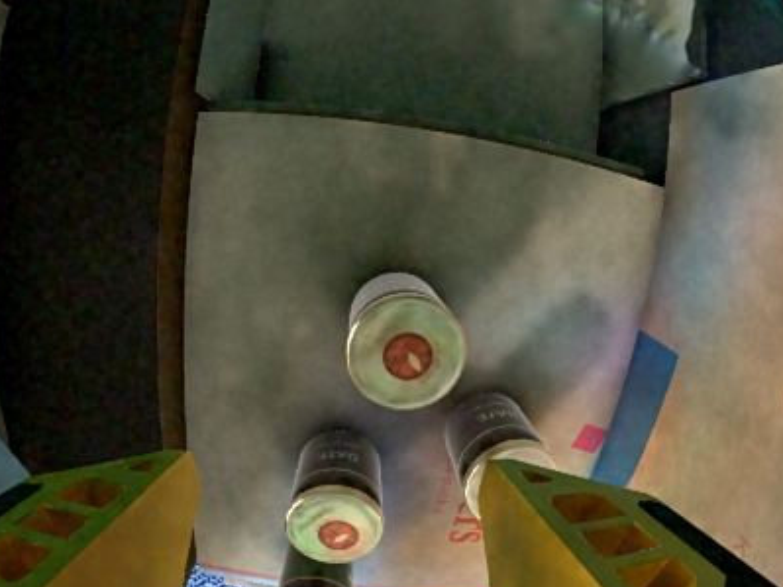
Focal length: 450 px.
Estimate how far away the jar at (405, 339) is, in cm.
18.1
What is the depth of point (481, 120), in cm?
28.8
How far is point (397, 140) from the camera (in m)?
0.21
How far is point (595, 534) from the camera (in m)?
0.06
